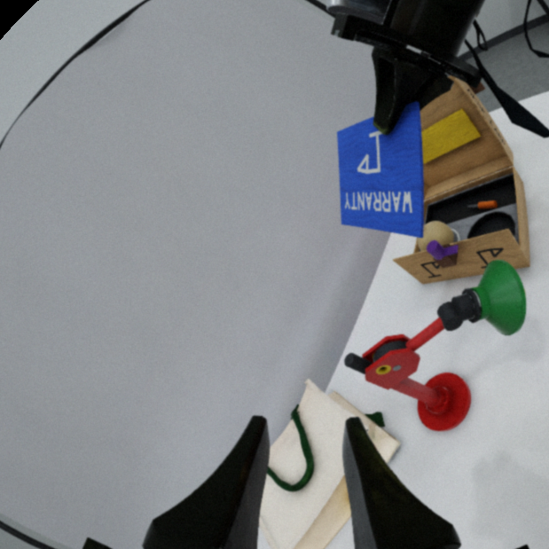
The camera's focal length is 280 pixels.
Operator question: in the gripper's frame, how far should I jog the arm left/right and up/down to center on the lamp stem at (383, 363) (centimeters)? Right 7.2 cm, down 5.8 cm.
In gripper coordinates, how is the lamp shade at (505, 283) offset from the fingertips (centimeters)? Right 17.6 cm, up 3.4 cm, forward 11.7 cm.
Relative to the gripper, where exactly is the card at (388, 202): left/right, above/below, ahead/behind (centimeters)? Right 7.0 cm, up 9.2 cm, forward 16.5 cm.
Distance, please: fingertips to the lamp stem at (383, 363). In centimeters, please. Approx. 16.6 cm.
